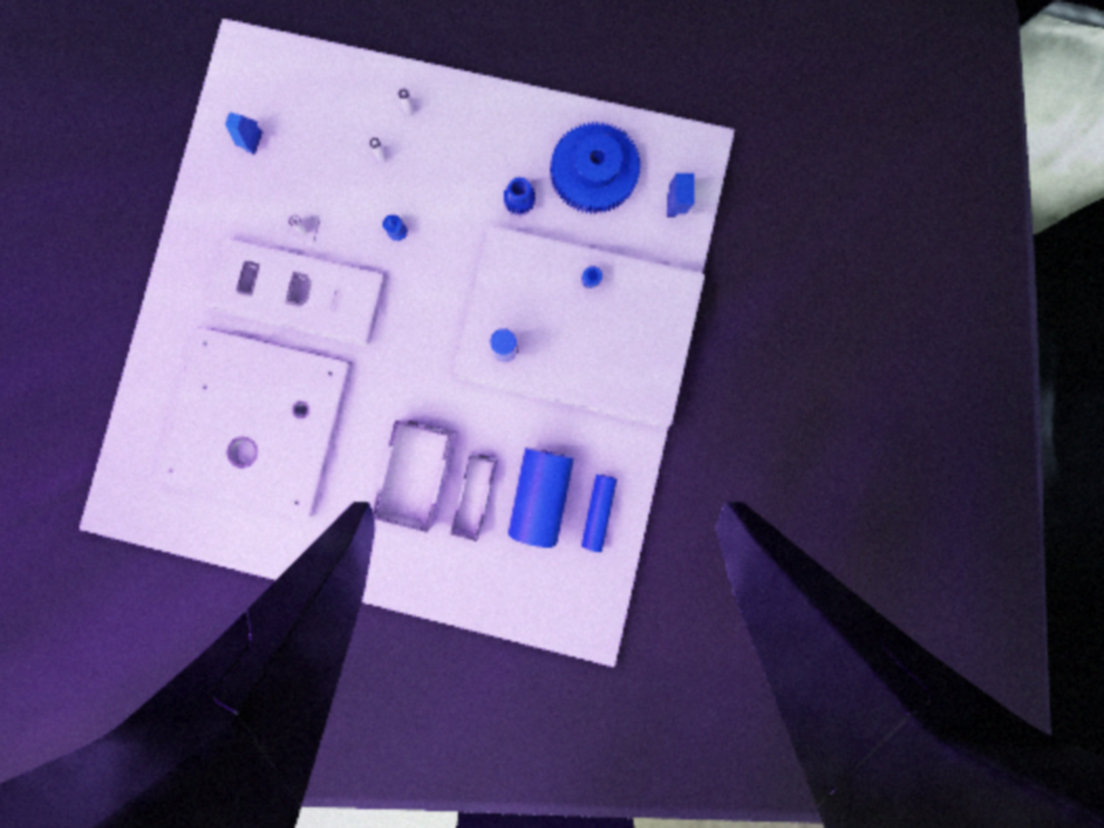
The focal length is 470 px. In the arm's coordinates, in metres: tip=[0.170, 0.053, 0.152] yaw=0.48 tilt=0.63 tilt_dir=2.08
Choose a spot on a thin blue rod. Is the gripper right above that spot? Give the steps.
Thin blue rod: at (599, 515)
Spot straight below the gripper: (530, 454)
Gap right in the image ≈ 0.045 m
Gap up in the image ≈ -0.041 m
Image right, in the arm's axes = (cos(yaw), sin(yaw)) = (cos(0.48), sin(0.48)) = (0.887, 0.462)
Image up, in the arm's axes = (-sin(yaw), cos(yaw)) = (-0.462, 0.887)
Move = gap right · image right + gap up · image up = 0.045 · (0.887, 0.462) + (-0.041) · (-0.462, 0.887) = (0.059, -0.016) m
Goal = tip + move = (0.170, 0.053) + (0.059, -0.016) = (0.229, 0.037) m
Distance to move = √(0.059² + (-0.016)²) = 0.061 m
Lined up (within 0.02 m)? 0.061 ≥ 0.02, so no
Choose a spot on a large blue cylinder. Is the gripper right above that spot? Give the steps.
Large blue cylinder: at (546, 502)
Spot straight below the gripper: (530, 454)
Gap right in the image ≈ 0.010 m
Gap up in the image ≈ -0.029 m
Image right, in the arm's axes = (cos(yaw), sin(yaw)) = (cos(0.48), sin(0.48)) = (0.887, 0.462)
Image up, in the arm's axes = (-sin(yaw), cos(yaw)) = (-0.462, 0.887)
Move = gap right · image right + gap up · image up = 0.010 · (0.887, 0.462) + (-0.029) · (-0.462, 0.887) = (0.022, -0.021) m
Goal = tip + move = (0.170, 0.053) + (0.022, -0.021) = (0.192, 0.032) m
Distance to move = √(0.022² + (-0.021)²) = 0.030 m
Lined up (within 0.02 m)? 0.030 ≥ 0.02, so no
